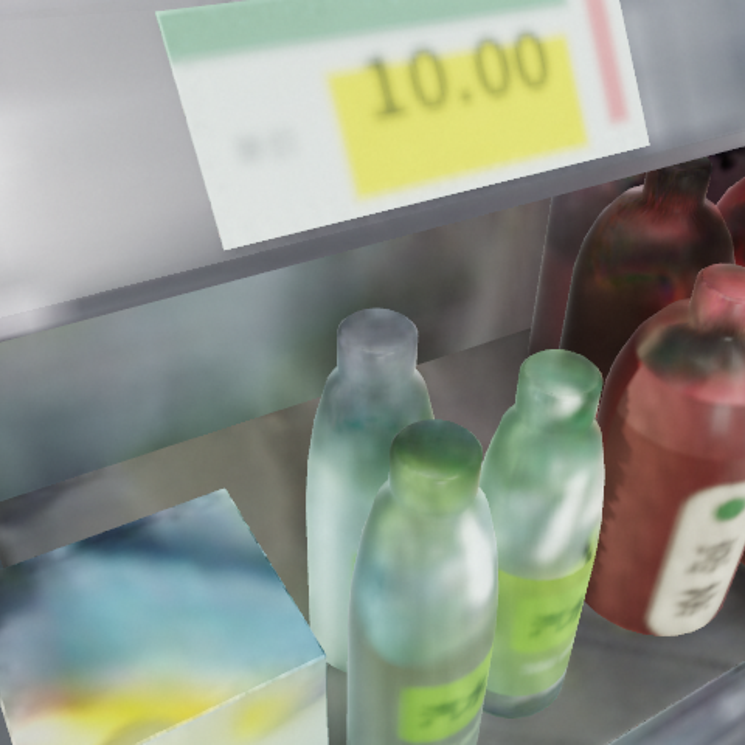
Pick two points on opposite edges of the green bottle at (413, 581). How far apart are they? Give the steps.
Actual size ~ 5.5 cm
Edge pixels: (351, 581), (498, 583)
Size in pixels = sqrt((498 - 351)**2 + (583 - 581)**2) = 147 px
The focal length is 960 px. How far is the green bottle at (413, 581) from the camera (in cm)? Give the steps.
Depth = focal length * actual size / size in pixels = 960 * 5.5 / 147 = 35.9 cm
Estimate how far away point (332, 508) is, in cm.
40.8
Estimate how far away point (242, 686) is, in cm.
34.8
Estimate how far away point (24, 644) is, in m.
0.354
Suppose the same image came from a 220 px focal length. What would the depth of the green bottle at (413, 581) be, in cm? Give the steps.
Depth = focal length * actual size / size in pixels = 220 * 5.5 / 147 = 8.2 cm
